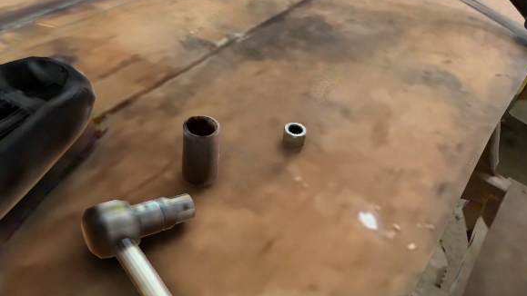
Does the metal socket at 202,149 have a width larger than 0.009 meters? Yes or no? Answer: yes
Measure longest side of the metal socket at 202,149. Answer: 0.042 meters
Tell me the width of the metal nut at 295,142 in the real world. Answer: 0.016 meters
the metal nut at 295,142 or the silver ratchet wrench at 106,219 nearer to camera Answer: the silver ratchet wrench
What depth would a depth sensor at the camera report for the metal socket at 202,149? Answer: 0.266 meters
